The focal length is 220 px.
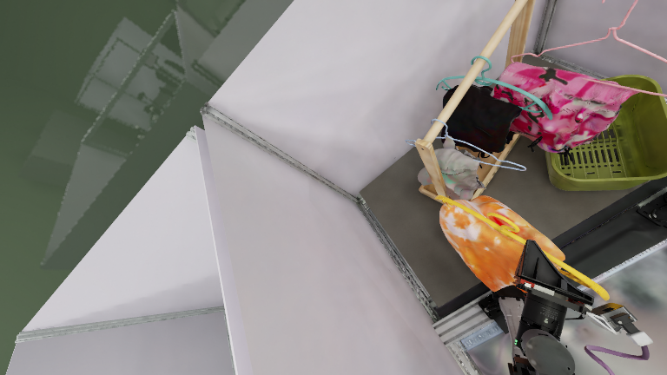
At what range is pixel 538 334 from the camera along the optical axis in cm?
36.2

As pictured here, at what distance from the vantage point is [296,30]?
59.3 cm

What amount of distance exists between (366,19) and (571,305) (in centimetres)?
81.5

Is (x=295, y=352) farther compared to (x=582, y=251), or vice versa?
(x=582, y=251)

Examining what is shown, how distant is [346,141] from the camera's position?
99.1cm

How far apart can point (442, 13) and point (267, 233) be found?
0.90 m

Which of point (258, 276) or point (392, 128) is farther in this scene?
point (392, 128)

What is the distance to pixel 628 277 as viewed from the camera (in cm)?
73.1

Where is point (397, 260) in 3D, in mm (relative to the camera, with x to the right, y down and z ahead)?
(336, 386, 1162)

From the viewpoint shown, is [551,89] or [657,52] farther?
[657,52]

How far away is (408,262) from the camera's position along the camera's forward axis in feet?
3.57

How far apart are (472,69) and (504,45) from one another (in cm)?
61.0

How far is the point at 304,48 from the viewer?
0.63m

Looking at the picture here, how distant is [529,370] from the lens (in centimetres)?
38.2

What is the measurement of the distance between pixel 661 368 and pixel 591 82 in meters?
0.86

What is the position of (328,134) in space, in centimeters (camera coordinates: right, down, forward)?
(-2.0, -22.0, 90.9)

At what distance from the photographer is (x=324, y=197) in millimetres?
983
